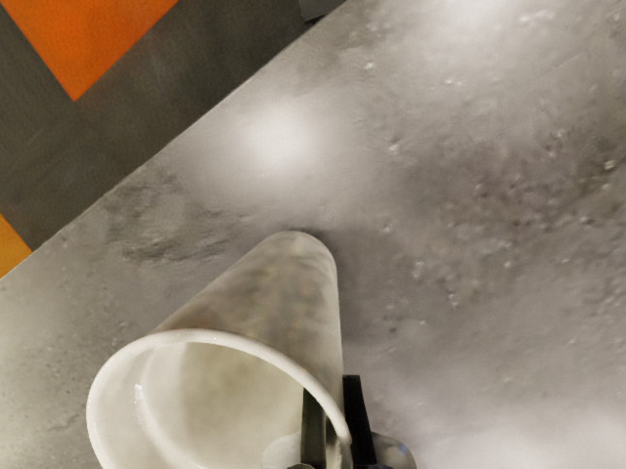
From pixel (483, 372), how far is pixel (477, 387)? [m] 0.014 m or so.
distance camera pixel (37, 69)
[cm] It's about 124.5 cm away.
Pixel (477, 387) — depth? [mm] I'd estimate 260 mm.
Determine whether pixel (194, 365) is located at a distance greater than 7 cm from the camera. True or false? true
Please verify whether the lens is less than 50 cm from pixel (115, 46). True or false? false
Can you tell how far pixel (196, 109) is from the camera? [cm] About 120.1 cm.
